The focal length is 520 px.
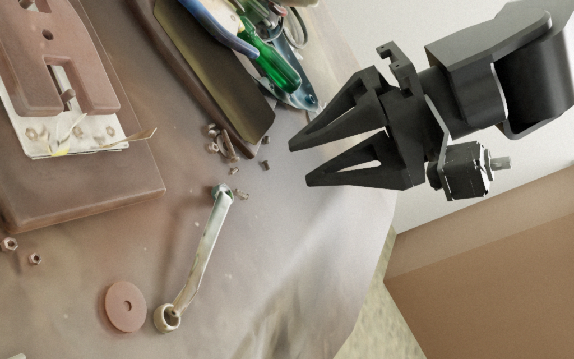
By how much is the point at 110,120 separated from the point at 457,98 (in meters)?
0.231

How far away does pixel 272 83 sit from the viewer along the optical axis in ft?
1.970

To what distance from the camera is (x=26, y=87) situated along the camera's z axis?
28.3 cm

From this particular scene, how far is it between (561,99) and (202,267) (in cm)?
27.1

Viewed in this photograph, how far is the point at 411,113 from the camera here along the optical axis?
0.354 meters

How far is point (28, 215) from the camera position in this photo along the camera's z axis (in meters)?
0.265

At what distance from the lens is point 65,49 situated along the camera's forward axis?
320mm

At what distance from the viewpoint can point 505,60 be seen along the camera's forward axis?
35.3 centimetres

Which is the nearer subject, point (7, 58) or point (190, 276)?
point (7, 58)

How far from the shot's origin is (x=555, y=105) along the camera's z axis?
0.362m

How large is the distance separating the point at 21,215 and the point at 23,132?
48mm

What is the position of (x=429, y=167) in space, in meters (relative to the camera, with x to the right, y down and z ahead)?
(0.086, -0.007, 0.314)

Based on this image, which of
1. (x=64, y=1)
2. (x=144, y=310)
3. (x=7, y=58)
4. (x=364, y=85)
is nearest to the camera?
(x=7, y=58)

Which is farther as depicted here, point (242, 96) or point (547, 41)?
point (242, 96)

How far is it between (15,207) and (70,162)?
48mm

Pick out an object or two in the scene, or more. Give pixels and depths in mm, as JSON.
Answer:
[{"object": "steel ring spanner", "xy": [173, 309], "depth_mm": 324}, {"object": "white slotted plate", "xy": [38, 133], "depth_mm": 289}, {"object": "dark olive strip", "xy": [199, 45], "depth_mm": 474}, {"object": "pinkish-brown disc", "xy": [119, 304], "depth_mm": 297}]

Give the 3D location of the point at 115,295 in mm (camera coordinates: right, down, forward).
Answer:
(-98, 66, 298)

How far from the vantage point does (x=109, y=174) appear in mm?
323
